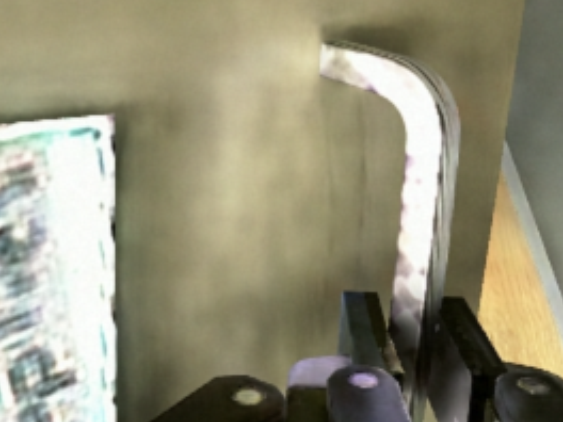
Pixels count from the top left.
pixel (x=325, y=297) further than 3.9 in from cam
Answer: Yes
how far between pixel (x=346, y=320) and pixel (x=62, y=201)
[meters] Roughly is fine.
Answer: It's about 0.07 m.
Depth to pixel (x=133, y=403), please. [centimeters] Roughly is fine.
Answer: About 14 cm.
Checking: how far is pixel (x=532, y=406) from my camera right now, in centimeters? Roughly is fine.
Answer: Around 12 cm.
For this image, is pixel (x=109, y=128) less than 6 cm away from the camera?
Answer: No
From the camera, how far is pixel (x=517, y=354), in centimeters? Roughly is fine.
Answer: Its depth is about 75 cm.
